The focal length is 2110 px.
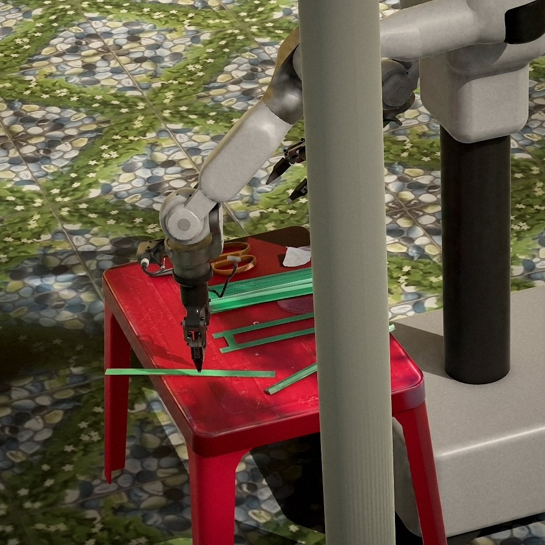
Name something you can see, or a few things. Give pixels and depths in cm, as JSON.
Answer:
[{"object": "long green strip", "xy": [219, 306], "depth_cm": 393.0}, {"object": "light green strip", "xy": [226, 373], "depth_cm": 373.8}, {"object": "protractor", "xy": [302, 303], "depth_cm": 392.7}, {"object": "white torn tissue", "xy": [304, 255], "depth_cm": 406.8}]

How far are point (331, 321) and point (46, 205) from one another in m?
3.002

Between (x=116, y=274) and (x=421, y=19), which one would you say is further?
(x=116, y=274)

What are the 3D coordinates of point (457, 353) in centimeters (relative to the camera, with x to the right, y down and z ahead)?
(35.7, 15.6, 405.7)

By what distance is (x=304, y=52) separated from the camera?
2.249m

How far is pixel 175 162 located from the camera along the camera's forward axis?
5.485 m

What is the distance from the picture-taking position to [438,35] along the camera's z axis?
3457mm

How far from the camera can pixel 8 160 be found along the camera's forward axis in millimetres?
5543

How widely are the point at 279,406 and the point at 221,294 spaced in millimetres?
221

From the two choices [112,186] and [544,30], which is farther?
[112,186]

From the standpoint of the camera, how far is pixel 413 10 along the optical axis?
11.367 feet

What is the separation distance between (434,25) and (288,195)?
1877 millimetres

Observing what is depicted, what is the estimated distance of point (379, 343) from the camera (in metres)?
2.428

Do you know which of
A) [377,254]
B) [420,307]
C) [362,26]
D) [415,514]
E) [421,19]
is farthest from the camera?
[420,307]

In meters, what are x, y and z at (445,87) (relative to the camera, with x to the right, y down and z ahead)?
(0.307, -0.328, 3.736)

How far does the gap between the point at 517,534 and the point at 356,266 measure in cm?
186.1

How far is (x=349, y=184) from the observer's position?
230.5cm

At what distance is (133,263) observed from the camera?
4092 millimetres
